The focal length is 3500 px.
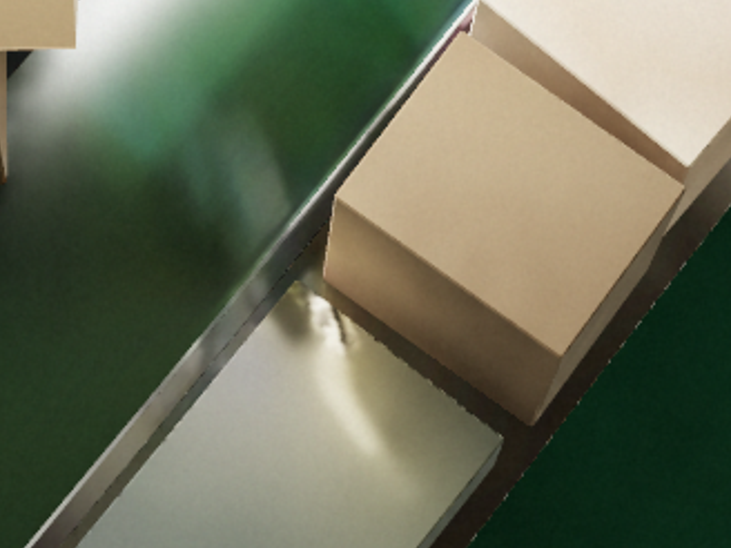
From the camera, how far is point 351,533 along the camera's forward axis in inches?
172.64

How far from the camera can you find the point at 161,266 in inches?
182.04

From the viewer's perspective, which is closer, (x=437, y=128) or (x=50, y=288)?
(x=437, y=128)

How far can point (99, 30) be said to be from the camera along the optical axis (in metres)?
4.71

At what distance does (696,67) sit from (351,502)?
0.69 m

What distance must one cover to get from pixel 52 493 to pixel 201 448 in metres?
0.25

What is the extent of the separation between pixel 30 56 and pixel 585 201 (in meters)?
0.85

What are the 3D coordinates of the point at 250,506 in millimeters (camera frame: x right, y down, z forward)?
(-143, 291, 4388)

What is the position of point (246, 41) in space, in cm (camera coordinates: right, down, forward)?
(-16.0, -31.3, 471.1)

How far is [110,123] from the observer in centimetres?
467.2

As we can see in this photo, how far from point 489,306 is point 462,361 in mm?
304

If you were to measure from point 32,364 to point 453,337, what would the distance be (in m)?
0.56

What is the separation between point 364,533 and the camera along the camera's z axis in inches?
172.68

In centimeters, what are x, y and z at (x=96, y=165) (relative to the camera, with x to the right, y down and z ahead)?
(-35.6, -14.4, 465.5)

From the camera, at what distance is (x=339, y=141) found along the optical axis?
4.68 metres

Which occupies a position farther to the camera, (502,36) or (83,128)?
(83,128)

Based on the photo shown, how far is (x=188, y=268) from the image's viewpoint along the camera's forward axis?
462.5 centimetres

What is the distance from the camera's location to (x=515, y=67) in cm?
444.5

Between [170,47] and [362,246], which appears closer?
[362,246]

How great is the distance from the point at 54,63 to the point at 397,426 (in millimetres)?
710

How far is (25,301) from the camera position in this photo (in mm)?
4602
